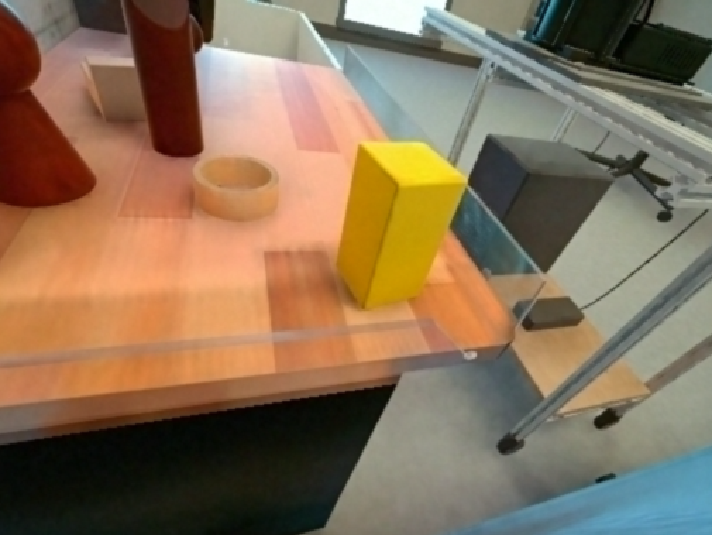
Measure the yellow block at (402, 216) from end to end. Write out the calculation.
Real size ≈ 6.5 cm
Edge pixels: (386, 304), (416, 142)
Apparent size = √((416 − 386)² + (304 − 142)²) = 165 px
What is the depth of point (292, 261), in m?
0.161
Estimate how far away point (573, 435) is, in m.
0.760
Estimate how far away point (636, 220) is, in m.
1.693
